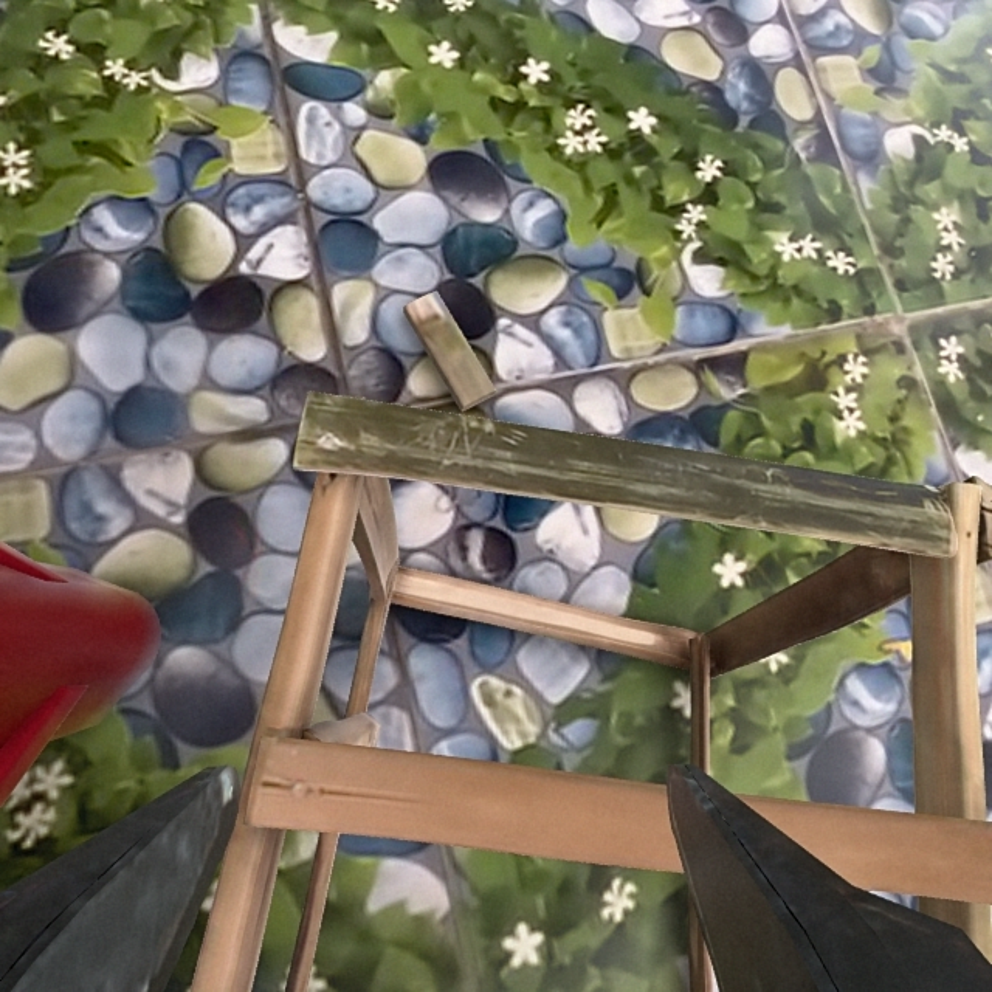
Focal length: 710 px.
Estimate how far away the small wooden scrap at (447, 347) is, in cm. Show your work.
Real span ≈ 8.0 cm
Edges: (418, 298), (479, 402)
Span in the image = √((479 - 418)² + (402 - 298)²) = 121 px
Depth = focal length × real span / span in the image = 710 × 8.0 / 121 = 46.9 cm
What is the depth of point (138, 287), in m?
0.448
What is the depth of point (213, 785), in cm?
7.7
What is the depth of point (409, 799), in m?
0.174
